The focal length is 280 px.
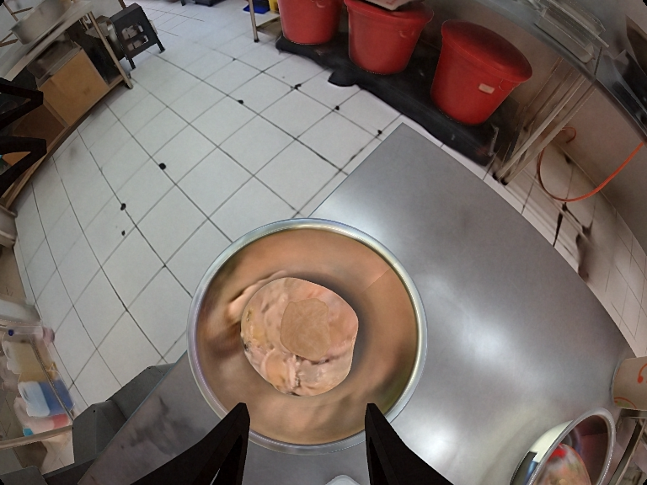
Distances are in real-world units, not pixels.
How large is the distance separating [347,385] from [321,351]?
5.9 cm

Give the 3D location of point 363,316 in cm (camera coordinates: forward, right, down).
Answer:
(25.4, 3.8, 7.0)

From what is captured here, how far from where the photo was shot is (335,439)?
161mm

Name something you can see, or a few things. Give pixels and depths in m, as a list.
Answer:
- red plastic bucket (462, 66): 0.961 m
- flat tan chicken (301, 325): 0.212 m

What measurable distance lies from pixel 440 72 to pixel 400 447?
1.537 metres

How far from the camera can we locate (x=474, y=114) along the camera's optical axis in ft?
3.904

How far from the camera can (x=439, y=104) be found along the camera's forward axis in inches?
50.64

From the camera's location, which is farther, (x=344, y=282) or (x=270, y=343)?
(x=344, y=282)

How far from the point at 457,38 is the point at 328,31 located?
882 millimetres

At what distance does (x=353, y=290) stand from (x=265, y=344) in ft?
0.311

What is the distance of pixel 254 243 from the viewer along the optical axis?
207 mm

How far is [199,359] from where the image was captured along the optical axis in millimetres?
173

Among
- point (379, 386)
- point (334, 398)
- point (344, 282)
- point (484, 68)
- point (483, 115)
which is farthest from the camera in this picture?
point (483, 115)

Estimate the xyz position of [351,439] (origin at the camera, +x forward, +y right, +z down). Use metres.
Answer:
(0.157, 0.020, 0.136)

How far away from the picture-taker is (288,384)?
21.5 cm

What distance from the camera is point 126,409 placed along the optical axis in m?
0.696

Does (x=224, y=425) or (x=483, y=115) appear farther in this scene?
(x=483, y=115)

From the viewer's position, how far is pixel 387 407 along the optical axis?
6.70 inches
